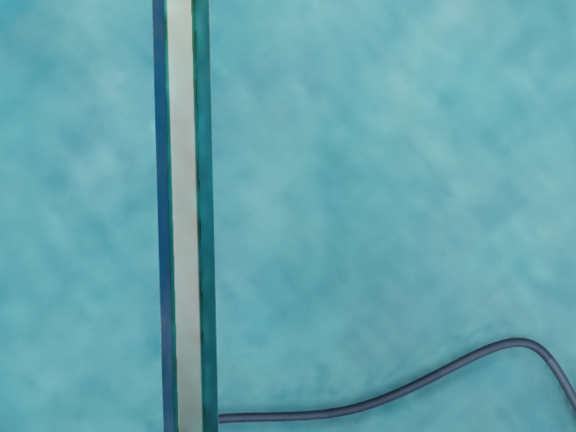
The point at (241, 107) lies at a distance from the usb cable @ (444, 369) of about 99mm.
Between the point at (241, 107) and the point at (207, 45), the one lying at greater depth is the point at (241, 107).
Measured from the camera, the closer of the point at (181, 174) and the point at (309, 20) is the point at (181, 174).
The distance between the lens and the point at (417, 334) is 301mm.
